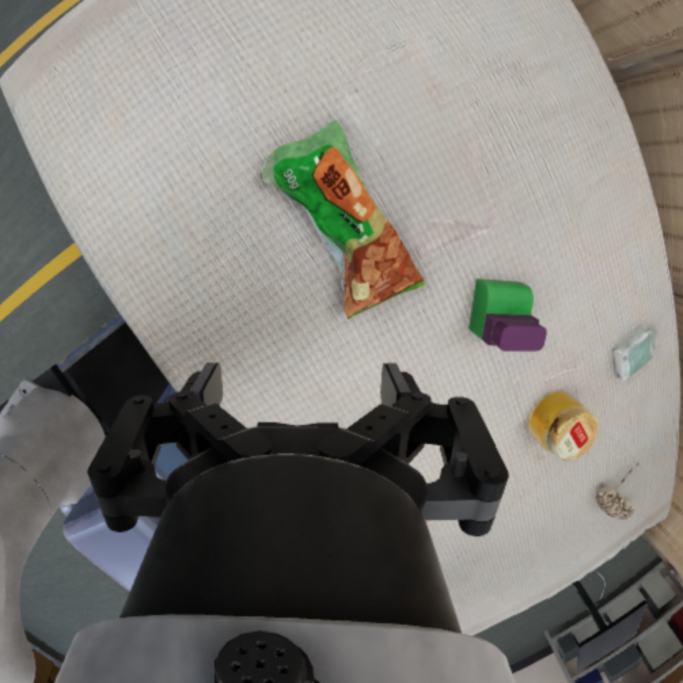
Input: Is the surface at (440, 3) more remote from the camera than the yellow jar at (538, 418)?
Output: No.
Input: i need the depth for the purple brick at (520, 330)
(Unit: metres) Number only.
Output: 0.391
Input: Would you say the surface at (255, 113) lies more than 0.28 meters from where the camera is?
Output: Yes.
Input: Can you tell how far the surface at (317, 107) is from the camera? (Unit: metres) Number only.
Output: 0.362
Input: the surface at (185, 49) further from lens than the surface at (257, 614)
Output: Yes.
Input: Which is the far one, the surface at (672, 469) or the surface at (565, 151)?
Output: surface at (672, 469)
